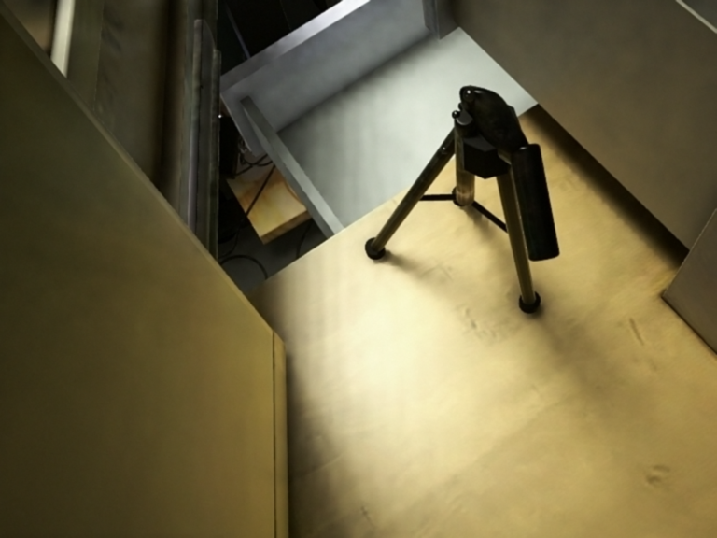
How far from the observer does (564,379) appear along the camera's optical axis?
1.866 feet

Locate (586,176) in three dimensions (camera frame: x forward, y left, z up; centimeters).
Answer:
(62.7, -18.5, 7.5)

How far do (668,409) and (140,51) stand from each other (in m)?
0.428

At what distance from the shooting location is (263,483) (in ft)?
1.650

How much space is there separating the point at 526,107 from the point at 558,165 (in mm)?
199

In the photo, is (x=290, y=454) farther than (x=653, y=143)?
Yes

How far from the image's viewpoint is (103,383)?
0.290 meters

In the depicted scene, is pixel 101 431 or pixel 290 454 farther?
pixel 290 454

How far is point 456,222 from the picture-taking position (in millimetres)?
628

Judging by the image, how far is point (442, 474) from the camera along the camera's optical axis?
55.6 cm

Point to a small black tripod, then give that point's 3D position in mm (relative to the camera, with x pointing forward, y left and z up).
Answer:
(496, 144), at (413, -74, 67)

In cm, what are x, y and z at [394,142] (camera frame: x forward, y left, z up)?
(82.1, -3.8, 13.4)

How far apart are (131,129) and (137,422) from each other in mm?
183

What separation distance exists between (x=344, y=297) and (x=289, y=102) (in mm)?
292

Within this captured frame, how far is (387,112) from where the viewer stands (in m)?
0.836

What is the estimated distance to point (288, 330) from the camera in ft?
2.016

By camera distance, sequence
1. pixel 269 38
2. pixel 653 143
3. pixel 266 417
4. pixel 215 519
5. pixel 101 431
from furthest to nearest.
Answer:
pixel 269 38
pixel 266 417
pixel 653 143
pixel 215 519
pixel 101 431

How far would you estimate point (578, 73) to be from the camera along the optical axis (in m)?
0.513
